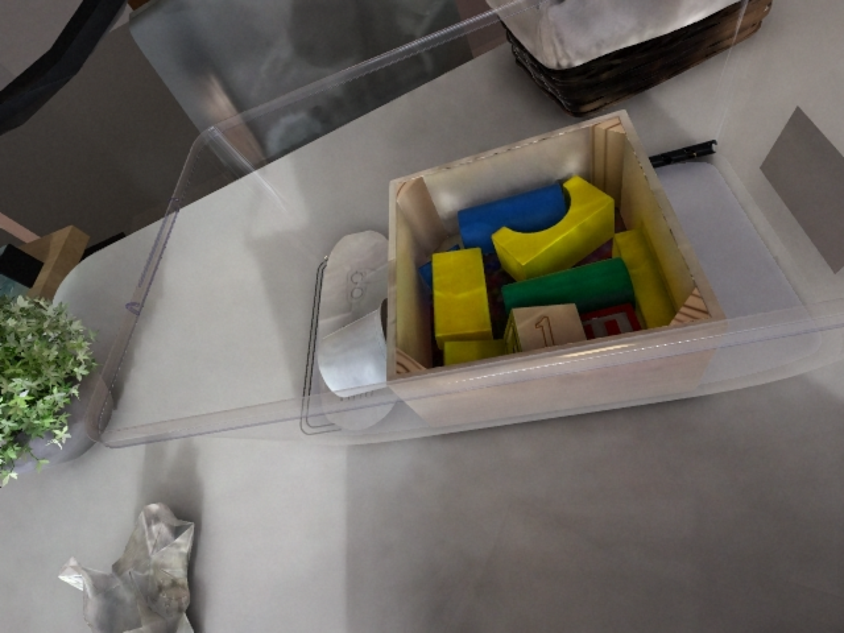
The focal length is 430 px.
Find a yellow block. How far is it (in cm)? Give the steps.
Location: (468, 319)
Opposite edges: (433, 301), (486, 294)
Size in the image = √((486 − 433)² + (301 − 294)²) = 53 px
Actual size ≈ 2.9 cm
Depth = focal length × actual size / size in the image = 430 × 2.9 / 53 = 23.5 cm
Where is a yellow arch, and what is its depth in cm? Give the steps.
Location: (555, 249)
Opposite edges: (505, 269), (609, 195)
Size in the image = √((609 − 505)² + (269 − 195)²) = 128 px
Actual size ≈ 6.7 cm
Depth = focal length × actual size / size in the image = 430 × 6.7 / 128 = 22.5 cm
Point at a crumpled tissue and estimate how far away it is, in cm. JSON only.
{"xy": [154, 583], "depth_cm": 22.9}
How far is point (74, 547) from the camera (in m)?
0.279
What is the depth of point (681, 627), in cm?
16.6
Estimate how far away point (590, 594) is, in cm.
18.0
